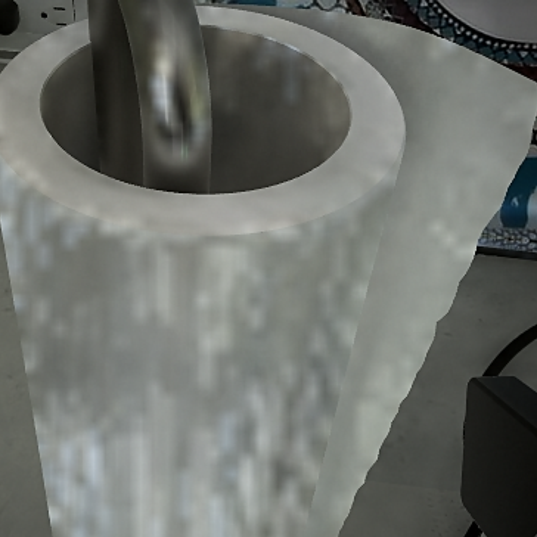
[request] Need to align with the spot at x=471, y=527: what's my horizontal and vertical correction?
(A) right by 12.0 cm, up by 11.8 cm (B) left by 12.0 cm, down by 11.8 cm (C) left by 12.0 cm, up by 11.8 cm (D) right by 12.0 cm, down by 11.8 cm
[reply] (D) right by 12.0 cm, down by 11.8 cm
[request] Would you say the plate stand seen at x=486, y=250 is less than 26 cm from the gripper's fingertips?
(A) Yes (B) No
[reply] (B) No
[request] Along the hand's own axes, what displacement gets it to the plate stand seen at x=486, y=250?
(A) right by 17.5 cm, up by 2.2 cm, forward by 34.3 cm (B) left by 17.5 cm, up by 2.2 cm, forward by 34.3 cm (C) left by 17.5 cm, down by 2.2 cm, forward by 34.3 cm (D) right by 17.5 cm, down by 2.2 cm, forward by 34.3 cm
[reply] (D) right by 17.5 cm, down by 2.2 cm, forward by 34.3 cm
